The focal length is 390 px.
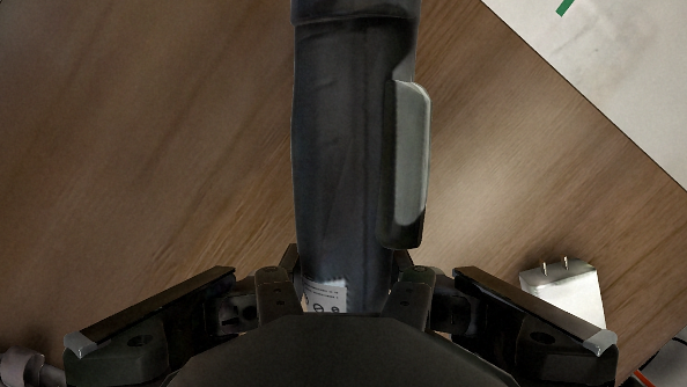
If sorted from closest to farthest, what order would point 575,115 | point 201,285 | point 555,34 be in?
1. point 201,285
2. point 575,115
3. point 555,34

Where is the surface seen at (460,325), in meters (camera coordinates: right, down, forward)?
(0.042, 0.047, 0.137)

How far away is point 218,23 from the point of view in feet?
0.73

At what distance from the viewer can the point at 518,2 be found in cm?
86.0

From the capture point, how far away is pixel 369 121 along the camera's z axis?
0.14 metres

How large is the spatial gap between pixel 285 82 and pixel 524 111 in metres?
0.14

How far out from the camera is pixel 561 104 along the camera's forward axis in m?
0.22

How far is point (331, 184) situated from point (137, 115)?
14.9cm

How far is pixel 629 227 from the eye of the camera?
23.7 cm

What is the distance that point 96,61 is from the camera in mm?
228

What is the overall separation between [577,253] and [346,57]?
0.20 m

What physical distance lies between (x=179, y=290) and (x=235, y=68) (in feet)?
0.47

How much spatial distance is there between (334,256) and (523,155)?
14.0cm

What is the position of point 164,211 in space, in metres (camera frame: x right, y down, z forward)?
(-0.112, 0.011, 0.245)

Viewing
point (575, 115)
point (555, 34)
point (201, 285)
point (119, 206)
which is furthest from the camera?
point (555, 34)

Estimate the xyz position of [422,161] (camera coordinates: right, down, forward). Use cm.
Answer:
(3.1, -1.2, 14.9)

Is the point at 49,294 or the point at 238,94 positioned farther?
the point at 49,294

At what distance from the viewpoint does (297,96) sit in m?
0.15

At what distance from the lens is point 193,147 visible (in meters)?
0.24

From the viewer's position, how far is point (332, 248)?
0.525 feet

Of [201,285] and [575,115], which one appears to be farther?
[575,115]

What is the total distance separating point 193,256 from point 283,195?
72mm

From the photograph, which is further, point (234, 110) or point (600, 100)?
point (600, 100)
